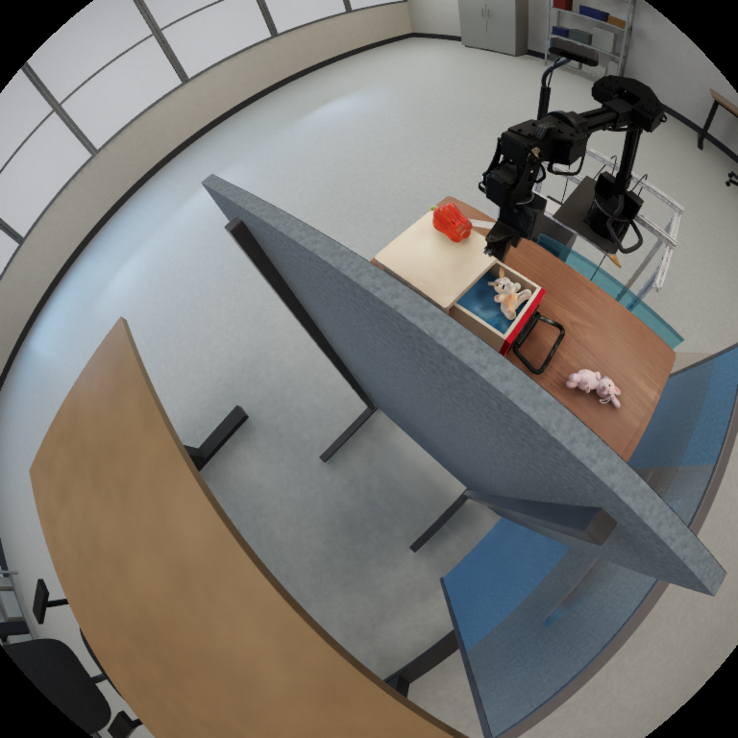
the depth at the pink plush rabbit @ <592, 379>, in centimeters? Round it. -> 41 centimeters
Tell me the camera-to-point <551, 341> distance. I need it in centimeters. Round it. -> 48 centimeters
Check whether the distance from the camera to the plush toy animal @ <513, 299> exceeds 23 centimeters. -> yes
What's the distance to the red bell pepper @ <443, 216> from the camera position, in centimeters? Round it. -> 43 centimeters
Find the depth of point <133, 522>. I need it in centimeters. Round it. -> 50 centimeters
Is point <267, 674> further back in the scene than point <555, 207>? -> no
